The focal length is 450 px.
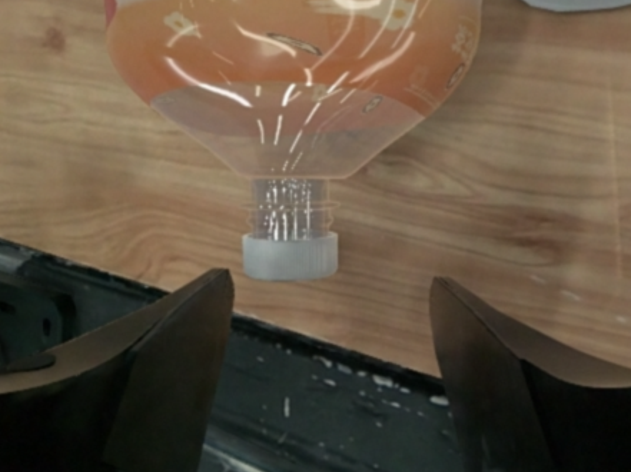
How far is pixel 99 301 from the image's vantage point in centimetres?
25.5

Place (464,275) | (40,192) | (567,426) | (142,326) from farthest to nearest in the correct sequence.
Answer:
(40,192)
(464,275)
(142,326)
(567,426)

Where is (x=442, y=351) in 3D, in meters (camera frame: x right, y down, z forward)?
(0.038, 0.034, 0.131)

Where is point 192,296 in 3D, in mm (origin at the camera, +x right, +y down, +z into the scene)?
(-31, 15, 117)

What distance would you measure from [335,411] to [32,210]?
0.211 meters

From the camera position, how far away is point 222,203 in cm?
21.0

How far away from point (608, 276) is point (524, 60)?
7.6 centimetres

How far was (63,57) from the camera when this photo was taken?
9.77 inches

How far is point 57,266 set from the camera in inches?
10.57

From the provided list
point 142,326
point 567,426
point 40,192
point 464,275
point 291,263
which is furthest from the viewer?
point 40,192

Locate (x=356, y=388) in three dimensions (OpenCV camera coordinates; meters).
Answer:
(0.018, 0.064, 0.187)

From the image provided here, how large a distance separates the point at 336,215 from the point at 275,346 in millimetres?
67

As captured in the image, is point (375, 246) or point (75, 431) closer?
point (75, 431)

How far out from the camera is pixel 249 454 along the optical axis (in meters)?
0.219

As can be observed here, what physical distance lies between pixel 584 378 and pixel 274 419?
6.70 inches

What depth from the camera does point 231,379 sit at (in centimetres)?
21.8

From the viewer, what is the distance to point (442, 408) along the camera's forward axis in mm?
170

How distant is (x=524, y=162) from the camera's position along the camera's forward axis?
0.148 metres

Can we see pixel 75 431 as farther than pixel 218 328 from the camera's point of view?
No

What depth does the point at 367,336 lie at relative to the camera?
7.22 inches

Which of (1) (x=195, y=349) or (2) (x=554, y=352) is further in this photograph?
(1) (x=195, y=349)

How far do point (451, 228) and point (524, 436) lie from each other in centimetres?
9.7
